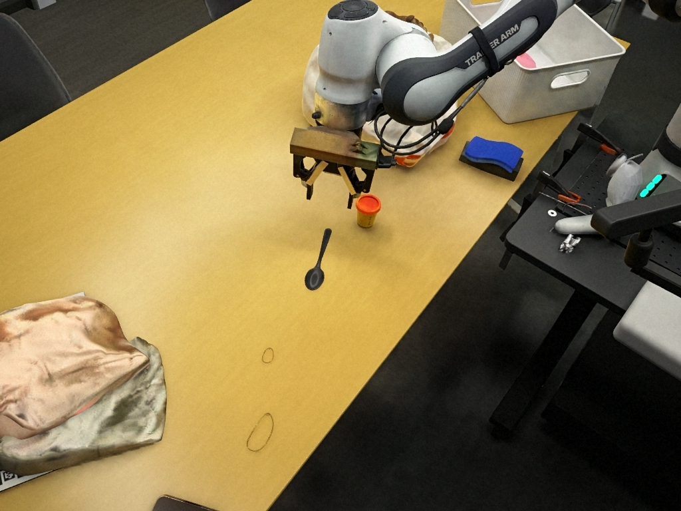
The surface at (x=387, y=234) sits 1236mm from the camera.
The distance from the camera to the surface at (x=597, y=145) is 1510mm.
The black spoon at (x=312, y=279) lies at roughly 1140mm from the camera.
Seen from the camera, the surface at (x=179, y=436) lies at a depth of 941mm.
The image puts the calibration board at (x=9, y=483) at a depth of 872mm.
The surface at (x=495, y=112) appears at a camera distance of 1514mm.
The surface at (x=354, y=275) is at a depth of 1163mm.
